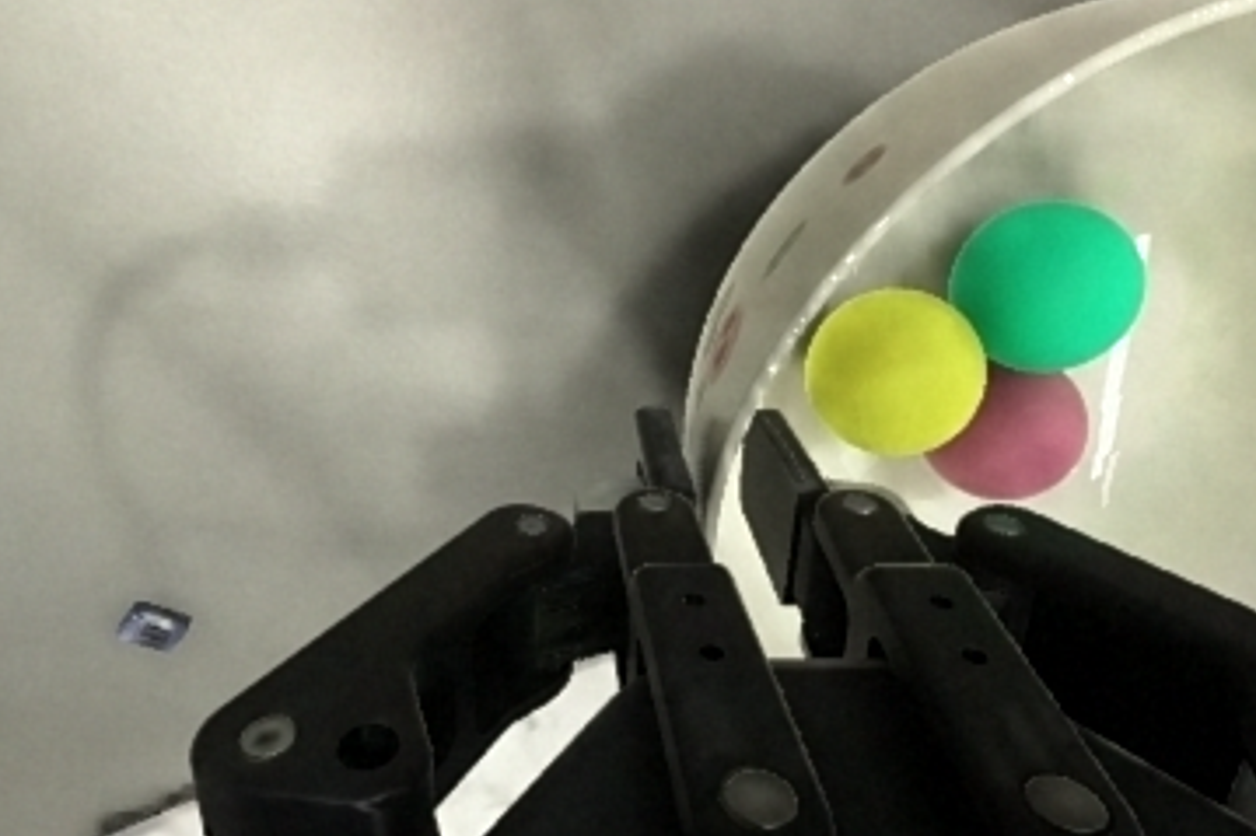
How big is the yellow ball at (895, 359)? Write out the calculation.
Actual size ≈ 3.7 cm
Opposite edges: (895, 290), (895, 454)
Apparent size = 454 - 290 = 164 px
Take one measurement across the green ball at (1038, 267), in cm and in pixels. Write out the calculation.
Actual size ≈ 3.8 cm
Opposite edges: (1003, 214), (1098, 356)
Apparent size = sqrt((1098 - 1003)^2 + (356 - 214)^2) = 171 px
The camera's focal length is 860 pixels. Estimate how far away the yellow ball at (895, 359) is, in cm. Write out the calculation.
Depth = focal length * actual size / apparent size = 860 * 3.7 / 164 = 19.4 cm
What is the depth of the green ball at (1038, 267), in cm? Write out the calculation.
Depth = focal length * actual size / apparent size = 860 * 3.8 / 171 = 19.1 cm
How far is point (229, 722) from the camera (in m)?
0.085
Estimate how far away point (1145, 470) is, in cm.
23.7
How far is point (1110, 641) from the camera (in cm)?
11.4
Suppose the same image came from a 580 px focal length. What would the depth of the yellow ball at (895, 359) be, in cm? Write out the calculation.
Depth = focal length * actual size / apparent size = 580 * 3.7 / 164 = 13.1 cm
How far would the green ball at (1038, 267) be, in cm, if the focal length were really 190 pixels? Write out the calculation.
Depth = focal length * actual size / apparent size = 190 * 3.8 / 171 = 4.2 cm
